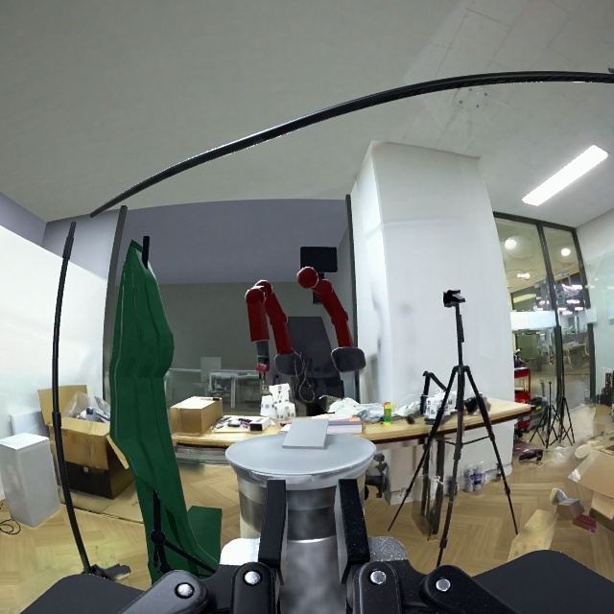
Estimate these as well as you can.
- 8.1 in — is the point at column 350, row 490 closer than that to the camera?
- Yes
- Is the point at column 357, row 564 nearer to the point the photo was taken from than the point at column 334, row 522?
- Yes
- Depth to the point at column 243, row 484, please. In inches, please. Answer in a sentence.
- The camera sees the point at column 243, row 484 at a depth of 5.6 in.
